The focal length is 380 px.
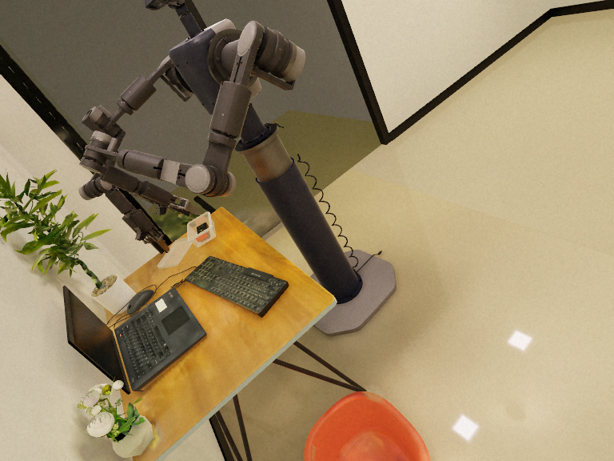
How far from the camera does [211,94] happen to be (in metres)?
1.24

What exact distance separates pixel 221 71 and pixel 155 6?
309mm

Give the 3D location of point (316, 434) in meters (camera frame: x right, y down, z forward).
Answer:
(0.034, 0.699, 1.294)

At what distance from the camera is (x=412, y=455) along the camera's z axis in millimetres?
1237

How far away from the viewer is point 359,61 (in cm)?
259.1

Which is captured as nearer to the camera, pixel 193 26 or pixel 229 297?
pixel 229 297

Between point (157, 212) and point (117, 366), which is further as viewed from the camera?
point (157, 212)

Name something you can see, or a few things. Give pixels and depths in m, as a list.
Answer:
- clear plastic box [198,221]: 1.576 m
- tall plant [118,291]: 1.330 m
- white flowers [129,434]: 0.833 m
- black laptop [150,347]: 1.090 m
- black keyboard [217,279]: 1.210 m
- clear box lid [166,261]: 1.507 m

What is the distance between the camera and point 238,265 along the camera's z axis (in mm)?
1231

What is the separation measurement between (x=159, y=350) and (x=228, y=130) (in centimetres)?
64.0

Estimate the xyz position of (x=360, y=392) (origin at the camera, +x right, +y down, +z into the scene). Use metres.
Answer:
(0.190, 0.571, 1.330)

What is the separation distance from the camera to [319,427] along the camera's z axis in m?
1.30

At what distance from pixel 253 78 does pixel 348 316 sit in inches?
44.25

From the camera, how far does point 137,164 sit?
959 millimetres

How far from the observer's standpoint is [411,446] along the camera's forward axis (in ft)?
3.97

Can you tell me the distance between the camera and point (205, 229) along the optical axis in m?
1.50

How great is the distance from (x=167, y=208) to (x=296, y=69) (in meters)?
0.60

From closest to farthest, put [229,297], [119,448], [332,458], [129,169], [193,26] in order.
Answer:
[119,448] < [129,169] < [229,297] < [193,26] < [332,458]
